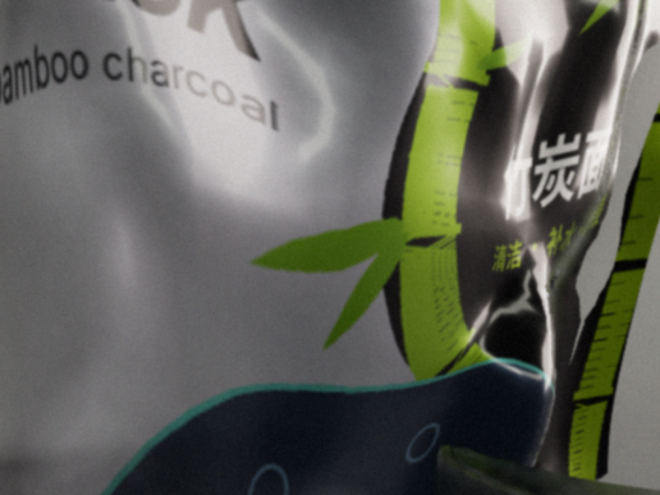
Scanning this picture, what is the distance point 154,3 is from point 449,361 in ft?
0.257

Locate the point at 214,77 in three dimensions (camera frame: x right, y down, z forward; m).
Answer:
(-0.012, -0.018, 0.107)

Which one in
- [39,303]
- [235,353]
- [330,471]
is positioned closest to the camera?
[39,303]

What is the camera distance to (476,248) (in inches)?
6.05

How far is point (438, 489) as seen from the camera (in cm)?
9.4

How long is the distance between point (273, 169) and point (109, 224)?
25 mm

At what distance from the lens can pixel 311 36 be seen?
0.119 m

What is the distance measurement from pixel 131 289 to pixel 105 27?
25 millimetres

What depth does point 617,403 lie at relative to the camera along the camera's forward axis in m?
0.219

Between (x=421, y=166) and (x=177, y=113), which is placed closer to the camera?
(x=177, y=113)

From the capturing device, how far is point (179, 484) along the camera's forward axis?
0.385 feet

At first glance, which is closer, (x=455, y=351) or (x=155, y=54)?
(x=155, y=54)

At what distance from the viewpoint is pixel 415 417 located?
0.153 meters

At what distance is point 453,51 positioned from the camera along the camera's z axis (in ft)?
0.445

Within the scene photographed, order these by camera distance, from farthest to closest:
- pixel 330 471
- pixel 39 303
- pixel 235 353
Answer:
pixel 330 471
pixel 235 353
pixel 39 303

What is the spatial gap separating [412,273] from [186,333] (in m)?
0.042

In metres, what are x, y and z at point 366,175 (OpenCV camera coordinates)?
(0.005, -0.009, 0.128)

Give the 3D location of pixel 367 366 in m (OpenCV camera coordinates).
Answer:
(0.005, 0.016, 0.139)

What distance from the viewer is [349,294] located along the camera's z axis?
13.2 cm

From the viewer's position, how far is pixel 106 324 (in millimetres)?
99

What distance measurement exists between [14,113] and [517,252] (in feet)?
0.321

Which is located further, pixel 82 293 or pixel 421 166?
pixel 421 166
